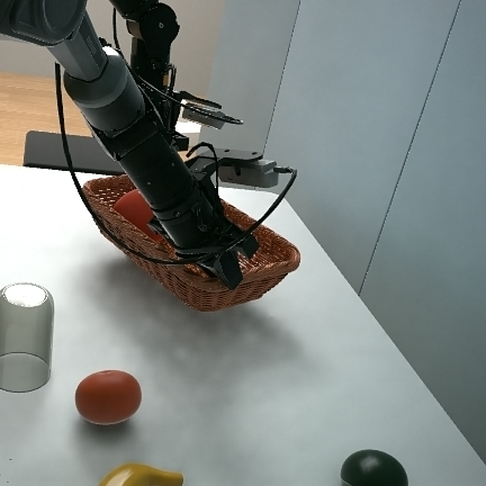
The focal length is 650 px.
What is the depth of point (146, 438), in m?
0.638
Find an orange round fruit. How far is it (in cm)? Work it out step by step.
Location: (124, 401)
Edges: (75, 397), (141, 397)
Size in the image = 141 − 75 = 66 px
True size ≈ 6.4 cm
Distance from the camera = focal length × true size / size in the image = 650 × 6.4 / 66 = 63.0 cm
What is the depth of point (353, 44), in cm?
117.1
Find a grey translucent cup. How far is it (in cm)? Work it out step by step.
Location: (12, 324)
Edges: (17, 392), (24, 282)
Size in the image = √((24 − 17)² + (392 − 282)²) = 110 px
True size ≈ 11.2 cm
Distance from the camera = focal length × true size / size in the image = 650 × 11.2 / 110 = 66.2 cm
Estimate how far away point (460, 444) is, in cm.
70.8
